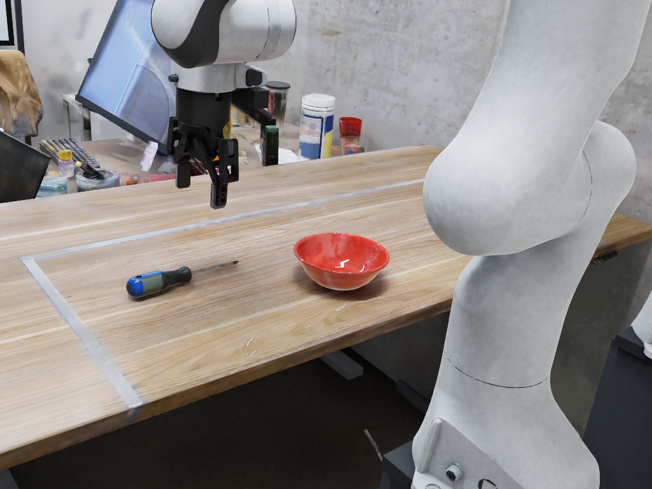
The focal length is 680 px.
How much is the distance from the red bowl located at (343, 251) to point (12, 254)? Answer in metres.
0.57 m

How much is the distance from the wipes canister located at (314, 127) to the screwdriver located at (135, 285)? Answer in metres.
1.21 m

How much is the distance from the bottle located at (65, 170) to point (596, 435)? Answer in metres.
1.46 m

